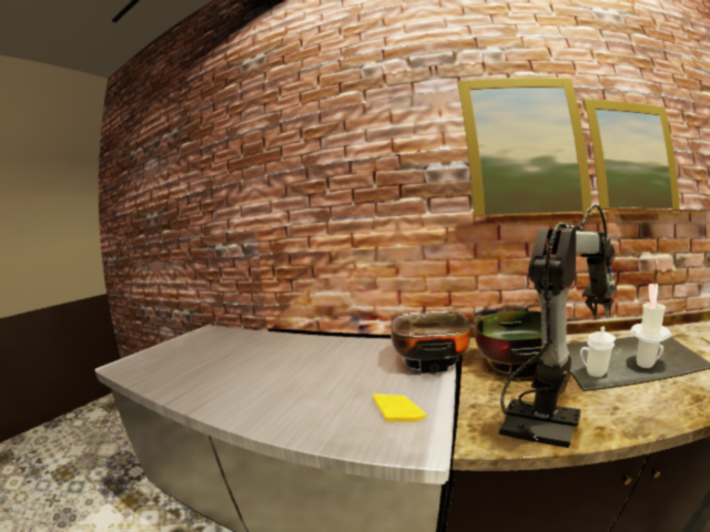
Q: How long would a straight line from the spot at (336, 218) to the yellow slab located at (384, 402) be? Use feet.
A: about 2.9 feet
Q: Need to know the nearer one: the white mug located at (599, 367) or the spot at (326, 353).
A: the white mug located at (599, 367)
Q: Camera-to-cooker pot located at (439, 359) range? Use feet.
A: about 3.4 feet
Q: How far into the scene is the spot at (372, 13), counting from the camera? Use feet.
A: about 4.2 feet
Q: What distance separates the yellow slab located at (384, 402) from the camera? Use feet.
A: about 2.8 feet
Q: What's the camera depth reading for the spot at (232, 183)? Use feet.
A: about 5.5 feet
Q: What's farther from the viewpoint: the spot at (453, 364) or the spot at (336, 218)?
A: the spot at (336, 218)
